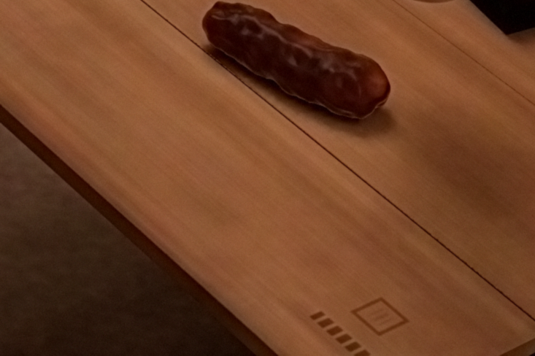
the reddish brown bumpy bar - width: 0.04 m.
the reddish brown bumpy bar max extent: 0.13 m.
